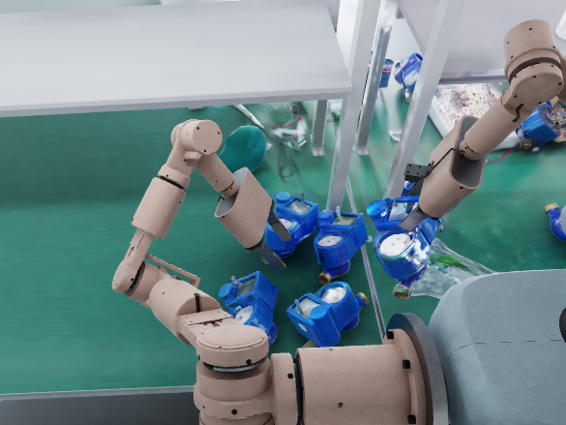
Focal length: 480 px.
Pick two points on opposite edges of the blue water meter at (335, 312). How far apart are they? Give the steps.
Physical size ~ 18.5 cm
Edges: (297, 330), (367, 297)
Apparent size = sqrt((367 - 297)**2 + (330 - 297)**2) = 77 px
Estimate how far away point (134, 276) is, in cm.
82.6
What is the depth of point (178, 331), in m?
0.64
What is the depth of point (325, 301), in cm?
109.0
